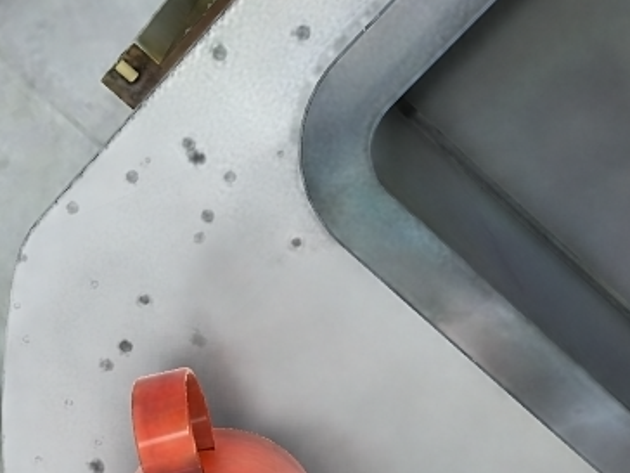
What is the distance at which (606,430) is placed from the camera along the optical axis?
27.1 centimetres

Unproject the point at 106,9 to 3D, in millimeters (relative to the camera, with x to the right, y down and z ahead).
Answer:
(-141, -154, 792)

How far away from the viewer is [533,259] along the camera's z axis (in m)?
0.306

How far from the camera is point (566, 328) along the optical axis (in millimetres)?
280

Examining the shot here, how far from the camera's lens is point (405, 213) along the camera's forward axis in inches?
9.98

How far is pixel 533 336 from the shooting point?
263 mm

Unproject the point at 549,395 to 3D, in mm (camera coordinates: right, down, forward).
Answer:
(51, 35, 269)

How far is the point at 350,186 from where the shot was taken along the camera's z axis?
251 millimetres

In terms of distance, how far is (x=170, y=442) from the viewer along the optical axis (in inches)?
9.18

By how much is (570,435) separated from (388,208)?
6.8 centimetres

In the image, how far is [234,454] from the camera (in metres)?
0.253

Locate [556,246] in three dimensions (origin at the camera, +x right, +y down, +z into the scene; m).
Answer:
(0.065, 0.003, 0.329)

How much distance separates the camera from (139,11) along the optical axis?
79.3cm
